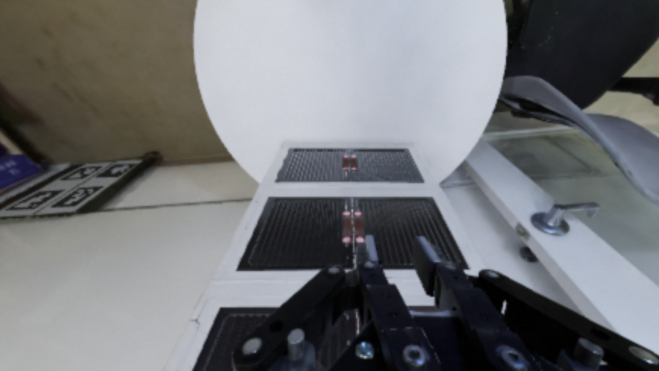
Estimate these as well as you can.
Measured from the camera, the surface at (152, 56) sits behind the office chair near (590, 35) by 62 cm.
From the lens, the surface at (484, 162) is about 94 cm away.
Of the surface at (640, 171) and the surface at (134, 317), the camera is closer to the surface at (640, 171).
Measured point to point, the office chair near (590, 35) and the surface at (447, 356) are 130 cm apart.
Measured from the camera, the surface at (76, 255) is 102 cm away.
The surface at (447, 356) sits 6 cm from the camera.
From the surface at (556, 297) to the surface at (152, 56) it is 205 cm.
